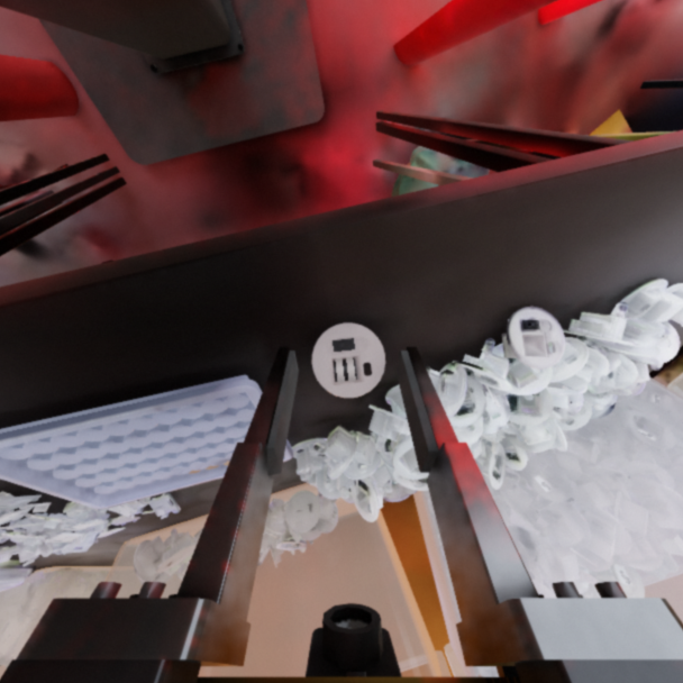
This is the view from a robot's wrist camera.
The distance from the camera to the white tray at [194, 436] is 6 in.
Seen from the camera, the point at [57, 218] lies at a depth of 16 in.
The direct distance between the point at [60, 648] and the white tray at [194, 436] works out to 4 in.
Comparing the point at [103, 562] and the point at [110, 391], the smaller distance from the camera belongs to the point at [110, 391].
When the point at [530, 206] and the point at [60, 648] are compared by distance to the camera, the closer is the point at [60, 648].
The segment joining the point at [530, 206] and the point at [66, 9] has a length of 16 in.
The camera's distance to the point at [66, 9] is greater than its distance to the point at [319, 256] by 4 in.
